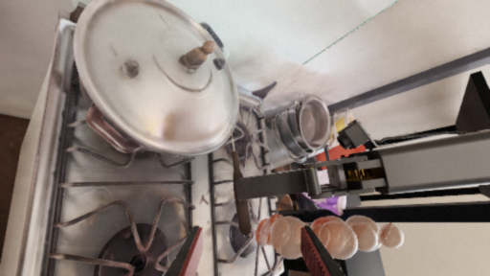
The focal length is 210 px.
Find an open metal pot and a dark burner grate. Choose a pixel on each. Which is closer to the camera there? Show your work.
Open metal pot: at (320, 123), depth ≈ 100.7 cm
Dark burner grate: at (60, 195), depth ≈ 28.5 cm
Compare the depths: 28.5 < 100.7
Answer: dark burner grate
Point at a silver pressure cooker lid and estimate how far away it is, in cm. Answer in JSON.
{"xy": [181, 117], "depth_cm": 28.5}
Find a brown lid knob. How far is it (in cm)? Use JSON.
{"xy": [188, 59], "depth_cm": 27.9}
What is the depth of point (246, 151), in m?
0.541
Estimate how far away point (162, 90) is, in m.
0.266
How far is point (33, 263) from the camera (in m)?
0.253
